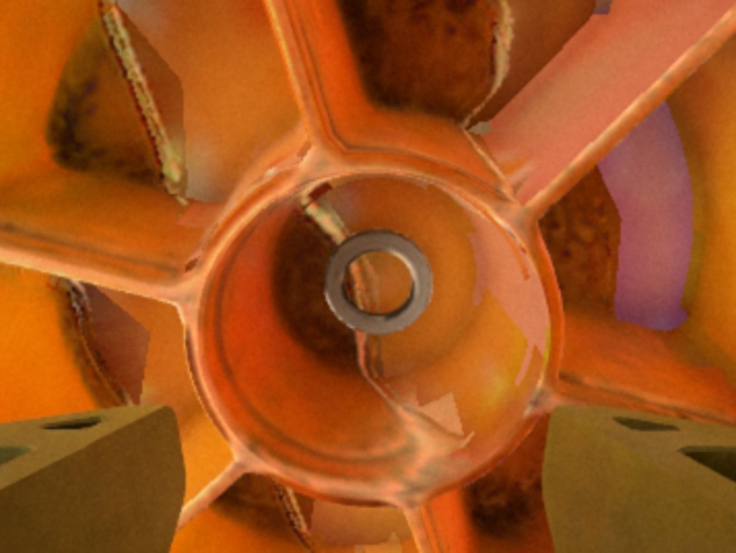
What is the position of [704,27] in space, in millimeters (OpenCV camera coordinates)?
(58, -42, 111)

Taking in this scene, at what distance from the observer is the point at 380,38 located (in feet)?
0.514

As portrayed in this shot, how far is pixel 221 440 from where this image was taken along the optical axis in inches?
5.80

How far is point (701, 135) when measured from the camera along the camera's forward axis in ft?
0.506

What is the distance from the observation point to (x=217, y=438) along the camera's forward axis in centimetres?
15.1

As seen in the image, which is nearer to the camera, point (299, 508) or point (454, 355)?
point (454, 355)

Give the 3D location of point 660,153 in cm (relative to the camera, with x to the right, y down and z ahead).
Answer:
(7.6, -3.1, 16.2)

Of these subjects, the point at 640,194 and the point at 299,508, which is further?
the point at 299,508

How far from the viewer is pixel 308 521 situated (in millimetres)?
193

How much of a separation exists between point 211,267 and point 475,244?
76 millimetres

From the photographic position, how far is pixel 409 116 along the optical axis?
5.85 inches

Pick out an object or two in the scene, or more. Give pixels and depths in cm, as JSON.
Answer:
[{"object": "large washer", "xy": [421, 285], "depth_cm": 16.9}]

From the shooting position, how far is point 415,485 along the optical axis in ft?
0.440

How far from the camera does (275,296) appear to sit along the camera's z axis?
17.2 cm

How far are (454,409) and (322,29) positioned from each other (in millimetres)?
91

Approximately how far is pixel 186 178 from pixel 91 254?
1.80 inches

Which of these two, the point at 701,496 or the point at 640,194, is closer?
the point at 701,496

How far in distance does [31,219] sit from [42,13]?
4.5 cm
